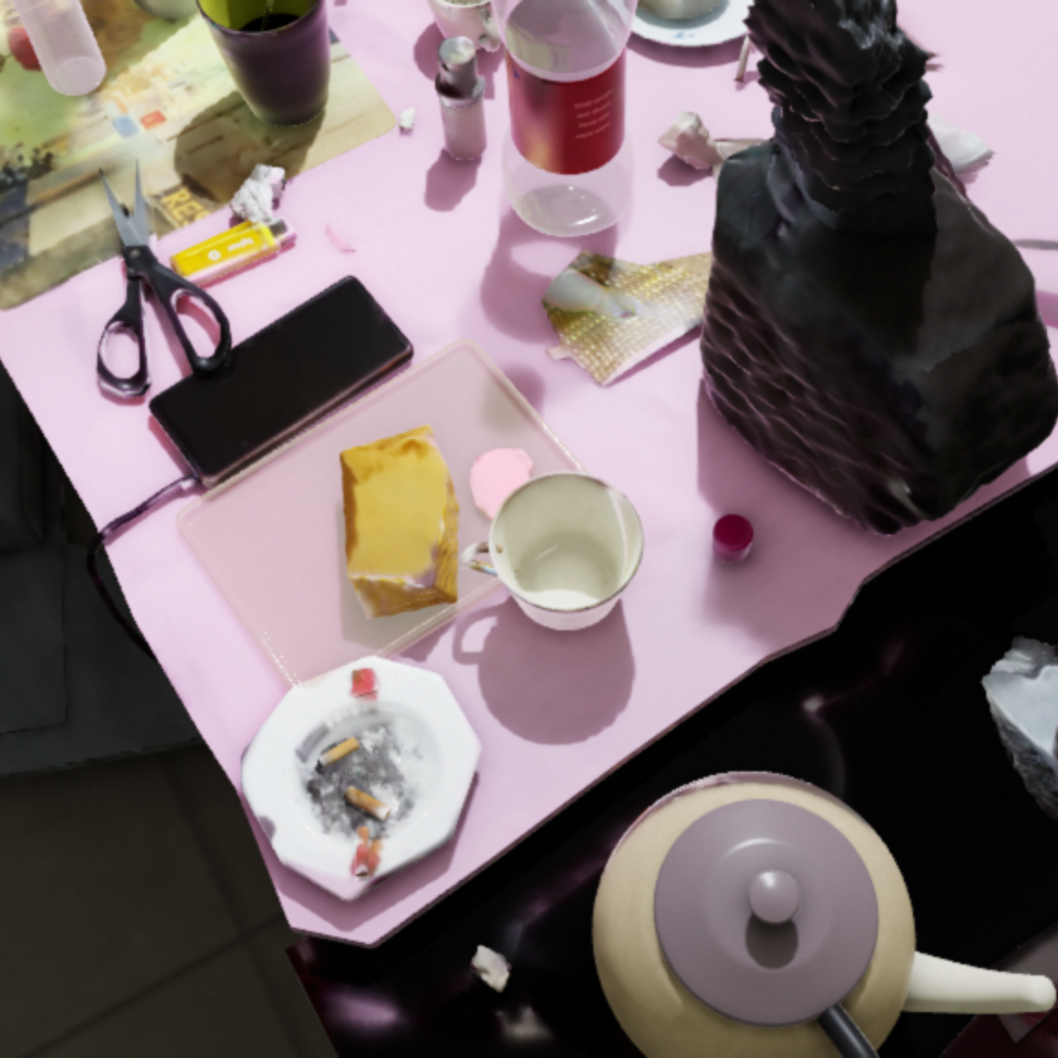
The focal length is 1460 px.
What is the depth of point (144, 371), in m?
0.971
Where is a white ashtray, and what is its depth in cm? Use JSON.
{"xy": [432, 785], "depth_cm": 85.1}
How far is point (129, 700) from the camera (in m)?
1.600
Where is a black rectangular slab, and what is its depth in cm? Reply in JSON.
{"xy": [309, 359], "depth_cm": 97.2}
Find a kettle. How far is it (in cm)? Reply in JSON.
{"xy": [731, 957], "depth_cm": 71.9}
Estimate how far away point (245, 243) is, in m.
1.013
